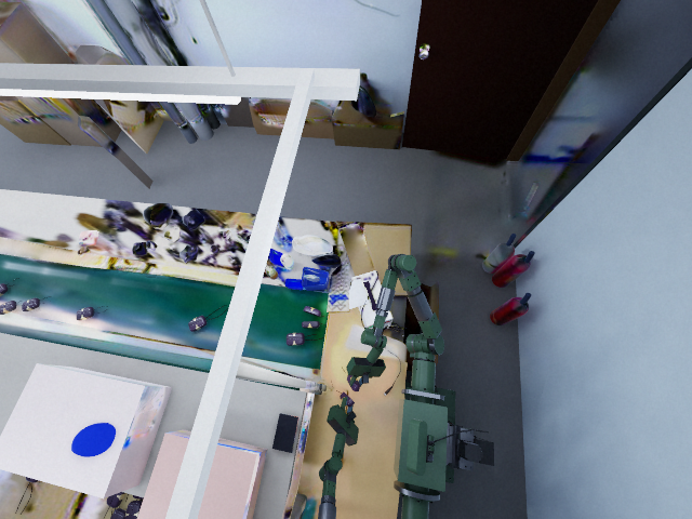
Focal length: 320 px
> Looking at this photo, what's the depth of the green conveyor belt at 159,303? No need to be exact.
1.9 m
> does the camera sit more than 1.2 m from the spot at pixel 398,244
True or false?
True
> For this image, determine the depth of the white post at 262,375. No need to be exact.
0.6 m
> Guess how far the spot at pixel 230,481 is from the lens. No need to be exact.
1.0 m
> Let me know the depth of the white carton at 134,403. No need to be exact.
1.0 m
> dist the white post at 262,375 to the white carton at 134,403? No need to be exact.
0.7 m
> Estimate how far from the lens the spot at pixel 191,301 is. No need to be exact.
1.9 m
> What's farther from the viewpoint: the spot at pixel 475,316 or the spot at pixel 161,315?
The spot at pixel 475,316
